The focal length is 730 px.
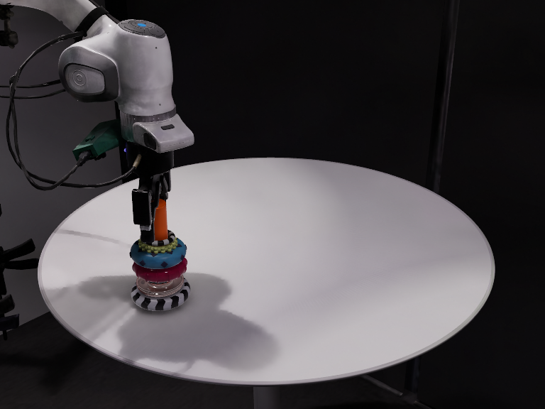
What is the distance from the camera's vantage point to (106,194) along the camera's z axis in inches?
68.43

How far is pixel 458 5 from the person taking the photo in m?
2.106

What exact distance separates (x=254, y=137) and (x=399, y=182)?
109.1 cm

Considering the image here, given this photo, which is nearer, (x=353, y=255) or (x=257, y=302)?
(x=257, y=302)

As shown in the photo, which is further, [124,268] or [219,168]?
[219,168]

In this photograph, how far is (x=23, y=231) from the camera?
118.13 inches

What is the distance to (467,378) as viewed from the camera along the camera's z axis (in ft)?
8.118

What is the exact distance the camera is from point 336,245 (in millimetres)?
1506

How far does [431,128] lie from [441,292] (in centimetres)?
100.3

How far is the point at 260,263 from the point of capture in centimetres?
144.3

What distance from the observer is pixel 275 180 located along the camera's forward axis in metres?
1.807

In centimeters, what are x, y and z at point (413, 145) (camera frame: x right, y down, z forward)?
(44.4, -18.7, 231.4)

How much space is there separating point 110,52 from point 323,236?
0.632 meters

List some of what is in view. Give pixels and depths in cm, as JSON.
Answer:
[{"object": "ring stacking rack", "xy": [179, 299], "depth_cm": 129.0}, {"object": "yellow-green ring", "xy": [147, 248], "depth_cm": 124.7}]

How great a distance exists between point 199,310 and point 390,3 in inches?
51.15

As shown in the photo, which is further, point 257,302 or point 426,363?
point 426,363

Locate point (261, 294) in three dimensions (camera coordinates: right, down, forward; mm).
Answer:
(-20, 164, 1342)

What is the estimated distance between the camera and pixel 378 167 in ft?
7.993
